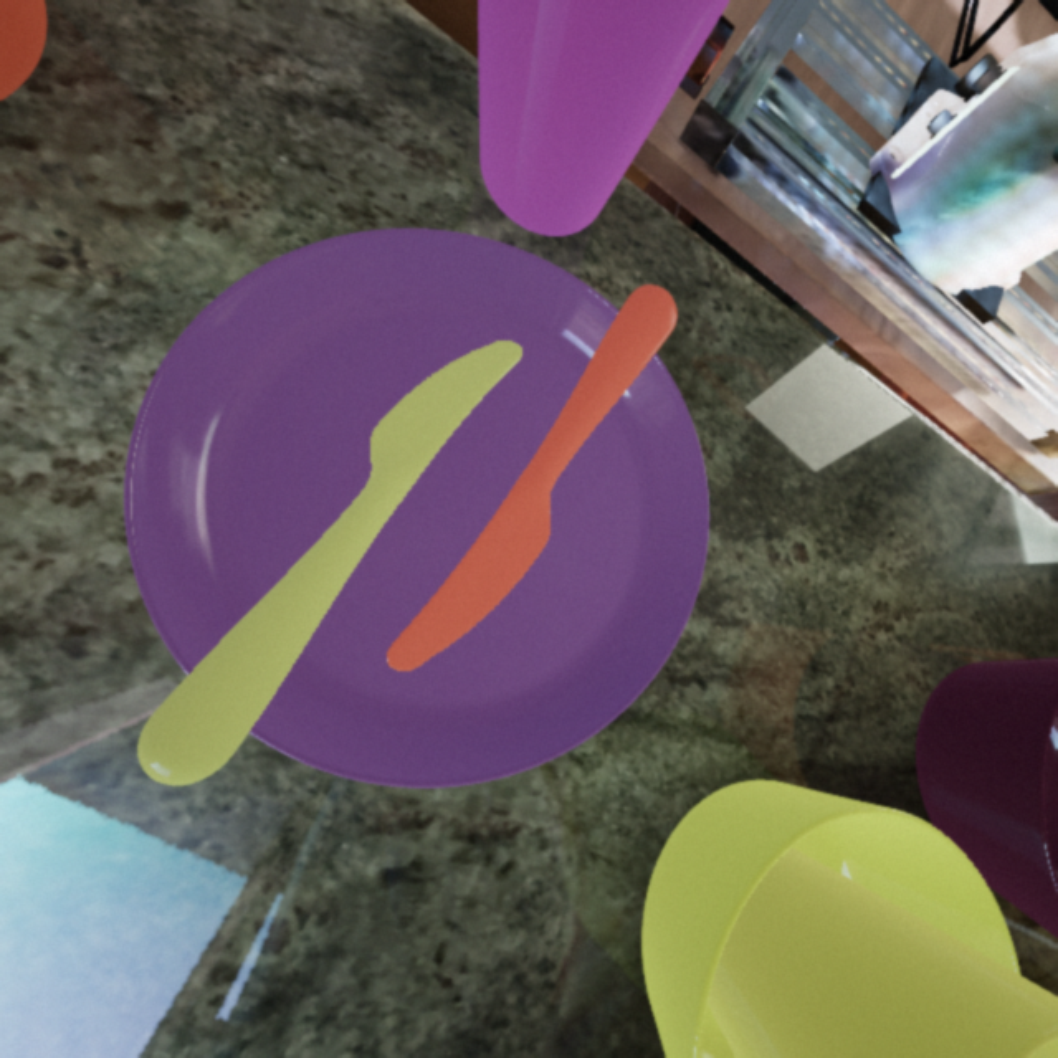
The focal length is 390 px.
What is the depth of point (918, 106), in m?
0.38
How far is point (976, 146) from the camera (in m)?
0.30
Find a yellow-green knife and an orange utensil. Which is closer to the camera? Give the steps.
Yellow-green knife: pixel (223, 688), depth: about 9.9 cm
Orange utensil: pixel (506, 557), depth: about 13.8 cm
Compare the depths: 9.9 < 13.8
Closer to the camera: yellow-green knife
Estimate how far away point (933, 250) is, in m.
0.34
